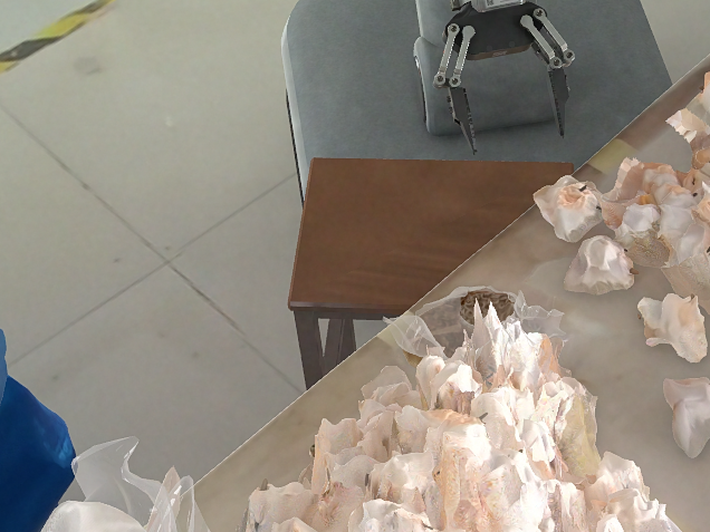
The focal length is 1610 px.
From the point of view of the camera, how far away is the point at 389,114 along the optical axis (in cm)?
235.9

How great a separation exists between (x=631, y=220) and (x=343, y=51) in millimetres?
979

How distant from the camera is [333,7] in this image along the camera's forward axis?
8.308 feet

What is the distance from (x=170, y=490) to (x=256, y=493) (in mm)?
89

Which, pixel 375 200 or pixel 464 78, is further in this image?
pixel 464 78

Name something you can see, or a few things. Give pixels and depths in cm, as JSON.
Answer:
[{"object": "clear bag", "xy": [108, 480], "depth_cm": 131.1}]

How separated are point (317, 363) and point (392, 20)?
2.282 ft

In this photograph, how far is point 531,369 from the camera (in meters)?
1.44

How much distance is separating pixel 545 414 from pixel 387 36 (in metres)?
1.18

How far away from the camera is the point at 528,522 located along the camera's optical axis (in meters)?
1.25

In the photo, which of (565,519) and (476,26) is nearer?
(565,519)

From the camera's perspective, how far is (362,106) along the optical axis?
93.46 inches

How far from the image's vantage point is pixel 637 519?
1.31 m

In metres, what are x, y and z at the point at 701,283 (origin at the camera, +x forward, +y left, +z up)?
(1.530, -0.330, -0.017)

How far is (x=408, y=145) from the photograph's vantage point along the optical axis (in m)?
2.31

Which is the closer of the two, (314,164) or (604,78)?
(314,164)

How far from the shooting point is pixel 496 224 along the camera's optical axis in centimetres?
198.9

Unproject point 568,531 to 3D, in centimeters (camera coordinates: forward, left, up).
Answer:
(129.0, -17.1, -21.3)
